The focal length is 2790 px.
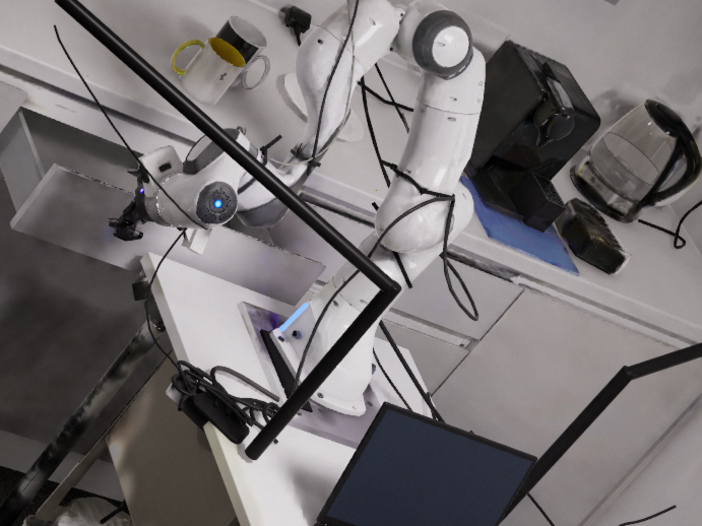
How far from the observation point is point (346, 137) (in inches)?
208.32

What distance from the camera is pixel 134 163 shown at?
16.898 ft

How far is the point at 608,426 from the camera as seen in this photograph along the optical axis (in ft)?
19.26

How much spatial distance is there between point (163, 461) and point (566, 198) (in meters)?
1.46

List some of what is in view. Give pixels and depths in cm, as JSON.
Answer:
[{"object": "glass kettle", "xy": [632, 161], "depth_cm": 585.1}, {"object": "blue cloth", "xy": [495, 223], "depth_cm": 546.3}, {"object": "white mug", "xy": [221, 65], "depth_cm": 499.4}, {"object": "coffee machine", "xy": [535, 94], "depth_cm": 547.5}, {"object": "laptop", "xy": [425, 475], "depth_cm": 448.1}]

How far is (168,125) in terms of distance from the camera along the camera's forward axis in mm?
4930

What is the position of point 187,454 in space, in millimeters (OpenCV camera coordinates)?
(-271, 318, 4631)

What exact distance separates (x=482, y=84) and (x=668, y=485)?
1.58 metres

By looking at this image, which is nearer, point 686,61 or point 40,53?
point 40,53

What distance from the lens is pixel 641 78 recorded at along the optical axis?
6.04m

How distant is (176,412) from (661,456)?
161.6 centimetres

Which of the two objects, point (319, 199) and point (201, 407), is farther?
point (319, 199)

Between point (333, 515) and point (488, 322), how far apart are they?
118.0cm

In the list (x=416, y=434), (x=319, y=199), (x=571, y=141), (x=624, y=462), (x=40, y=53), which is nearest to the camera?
(x=416, y=434)

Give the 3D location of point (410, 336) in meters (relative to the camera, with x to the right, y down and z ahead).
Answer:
(0.118, 0.145, 5.497)

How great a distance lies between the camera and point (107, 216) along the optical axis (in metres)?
4.76

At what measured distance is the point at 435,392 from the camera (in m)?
5.63

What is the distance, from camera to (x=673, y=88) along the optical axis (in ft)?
20.00
